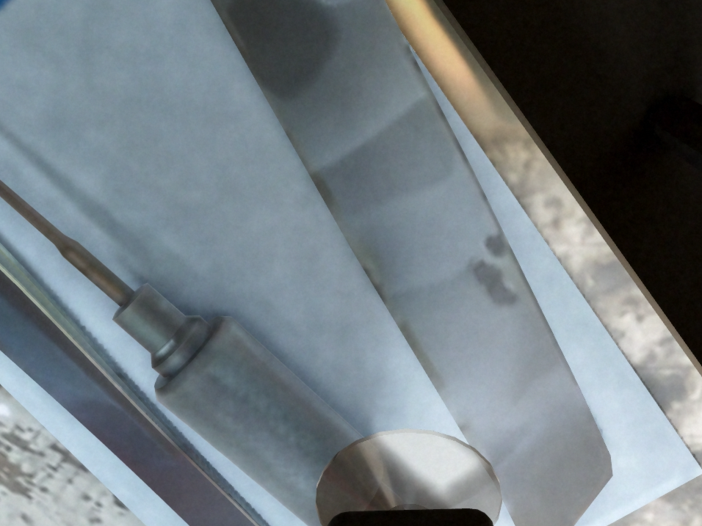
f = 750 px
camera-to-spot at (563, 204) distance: 117 millimetres
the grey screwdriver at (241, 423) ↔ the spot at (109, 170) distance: 43 millimetres
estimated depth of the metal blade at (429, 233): 115 millimetres
